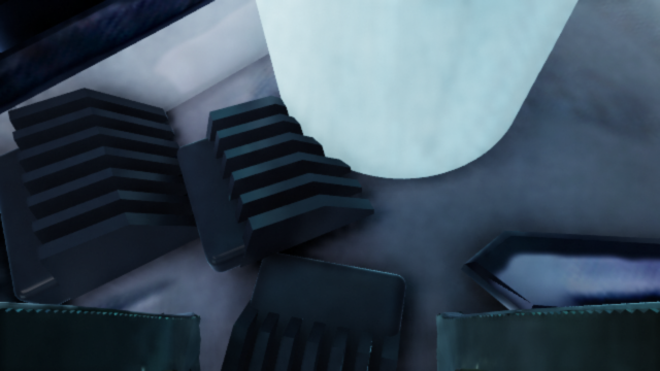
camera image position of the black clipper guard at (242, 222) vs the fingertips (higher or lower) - Higher
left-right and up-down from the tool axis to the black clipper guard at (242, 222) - Left 0.018 metres and up 0.023 metres
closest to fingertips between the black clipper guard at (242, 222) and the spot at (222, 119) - The black clipper guard at (242, 222)
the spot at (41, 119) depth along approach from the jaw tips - 0.023 metres
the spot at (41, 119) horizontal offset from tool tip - Left 0.069 metres
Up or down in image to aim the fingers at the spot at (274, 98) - Up
